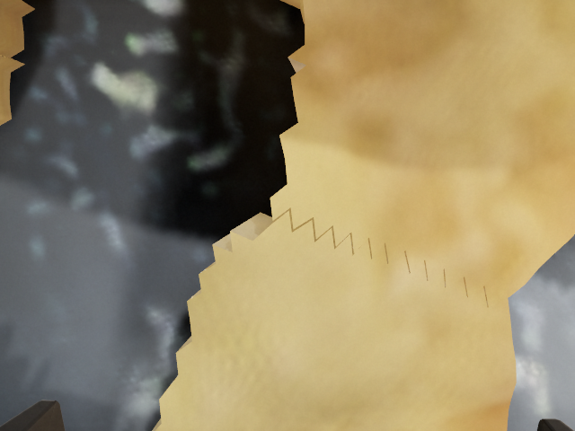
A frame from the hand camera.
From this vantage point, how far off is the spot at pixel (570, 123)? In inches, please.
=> 5.1 inches.
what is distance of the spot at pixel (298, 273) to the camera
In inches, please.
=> 4.7 inches.
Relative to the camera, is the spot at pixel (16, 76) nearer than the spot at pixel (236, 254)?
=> No.
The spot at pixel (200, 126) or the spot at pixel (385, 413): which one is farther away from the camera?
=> The spot at pixel (200, 126).
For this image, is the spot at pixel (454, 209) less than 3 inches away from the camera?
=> No.
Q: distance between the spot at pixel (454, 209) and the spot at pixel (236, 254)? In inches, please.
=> 1.8 inches.
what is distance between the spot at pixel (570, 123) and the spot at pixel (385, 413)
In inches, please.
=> 2.7 inches.
